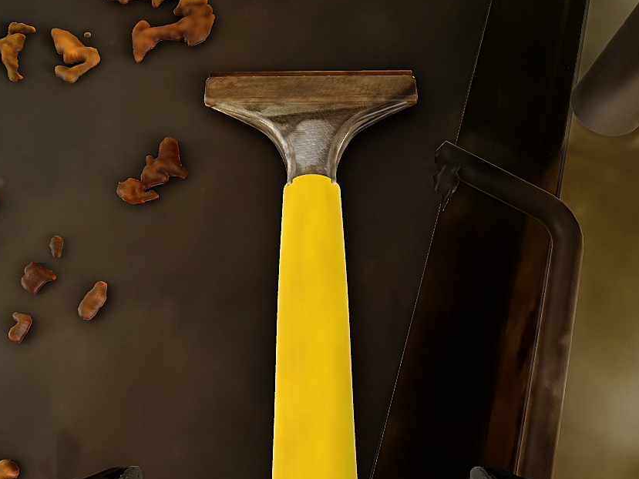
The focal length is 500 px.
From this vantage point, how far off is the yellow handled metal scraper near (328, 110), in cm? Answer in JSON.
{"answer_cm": 22.7}
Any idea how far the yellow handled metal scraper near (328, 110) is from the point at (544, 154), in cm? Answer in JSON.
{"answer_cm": 14.0}
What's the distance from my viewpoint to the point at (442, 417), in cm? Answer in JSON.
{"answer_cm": 25.0}
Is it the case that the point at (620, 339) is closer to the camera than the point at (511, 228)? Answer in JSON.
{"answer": true}
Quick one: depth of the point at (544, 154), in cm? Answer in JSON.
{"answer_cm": 29.1}
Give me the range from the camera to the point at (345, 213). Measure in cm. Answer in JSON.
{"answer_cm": 22.1}
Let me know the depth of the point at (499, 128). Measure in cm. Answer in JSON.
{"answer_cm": 31.4}
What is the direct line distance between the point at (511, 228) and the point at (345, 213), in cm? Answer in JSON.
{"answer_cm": 12.0}
